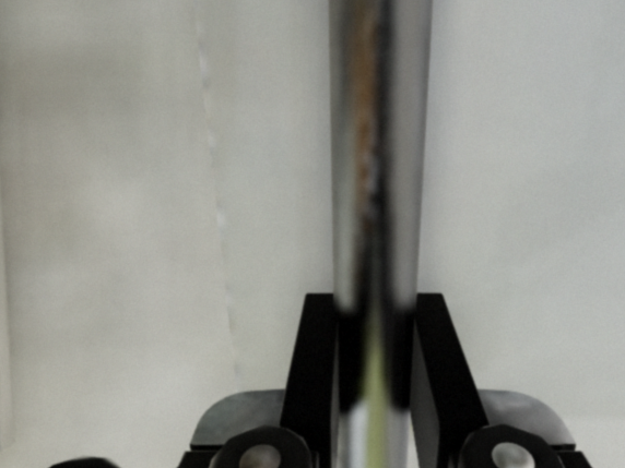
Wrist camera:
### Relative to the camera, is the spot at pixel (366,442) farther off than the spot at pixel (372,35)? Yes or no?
yes

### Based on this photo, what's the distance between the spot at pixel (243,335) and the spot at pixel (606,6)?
11.3 cm

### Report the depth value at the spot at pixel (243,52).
10.0 cm

